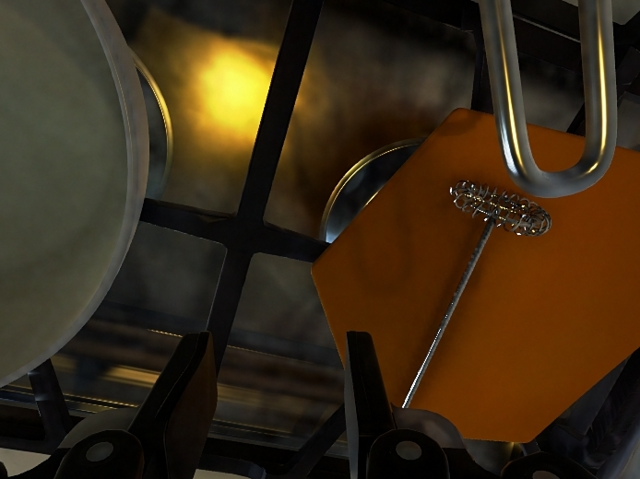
Can you see if the coil whisk is left of the fingertips? True or false?
false
you're the gripper. is the spot at pixel (58,344) less than 10cm from your fingertips? True or false?
true
Distance from the jaw tips to the coil whisk along the approach axis?
about 7.4cm
Quick one: lateral offset from the jaws to the spot at pixel (539,356)?
right 12.9cm
